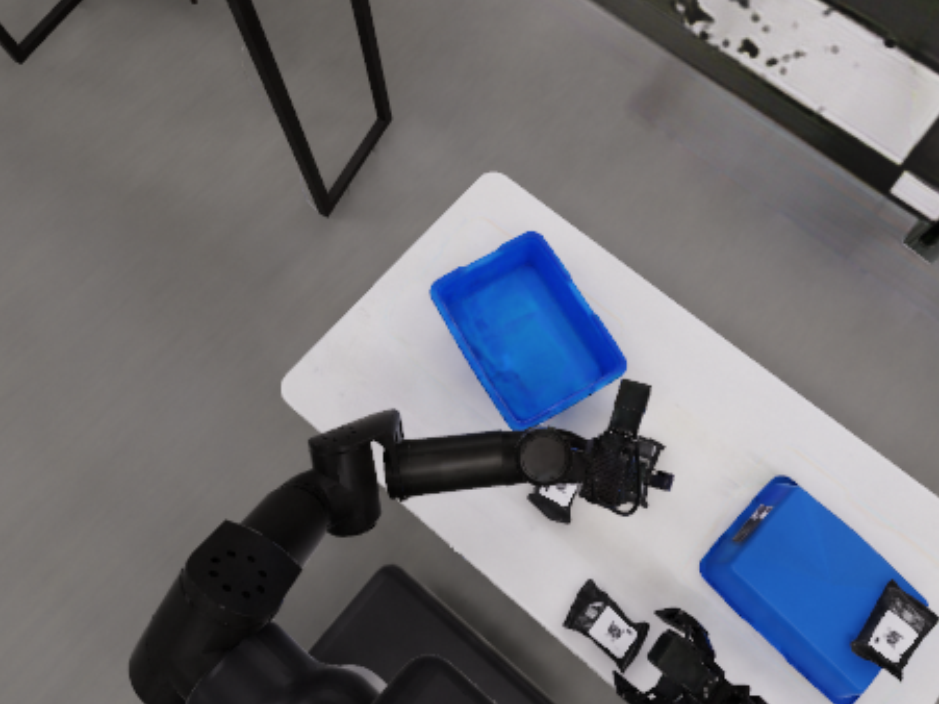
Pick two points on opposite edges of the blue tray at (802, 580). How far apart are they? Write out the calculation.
True size: about 22.9 cm
Edge pixels: (766, 639), (863, 538)
Size in pixels = sqrt((863 - 766)^2 + (639 - 538)^2) = 140 px
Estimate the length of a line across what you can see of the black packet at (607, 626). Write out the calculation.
True size: about 12.7 cm
Edge pixels: (574, 601), (639, 651)
Size in pixels = sqrt((639 - 574)^2 + (651 - 601)^2) = 82 px
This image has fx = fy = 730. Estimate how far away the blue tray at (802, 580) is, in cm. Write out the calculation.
Distance = focal length * true size / size in pixels = 730 * 22.9 / 140 = 119.4 cm
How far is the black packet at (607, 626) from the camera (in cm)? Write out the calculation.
Distance = focal length * true size / size in pixels = 730 * 12.7 / 82 = 113.1 cm
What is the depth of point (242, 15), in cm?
147.0
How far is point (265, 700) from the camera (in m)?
0.59
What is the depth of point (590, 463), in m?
0.94
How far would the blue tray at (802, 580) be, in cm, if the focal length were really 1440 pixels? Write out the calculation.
Distance = focal length * true size / size in pixels = 1440 * 22.9 / 140 = 235.5 cm
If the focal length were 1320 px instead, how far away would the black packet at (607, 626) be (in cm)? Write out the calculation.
Distance = focal length * true size / size in pixels = 1320 * 12.7 / 82 = 204.4 cm
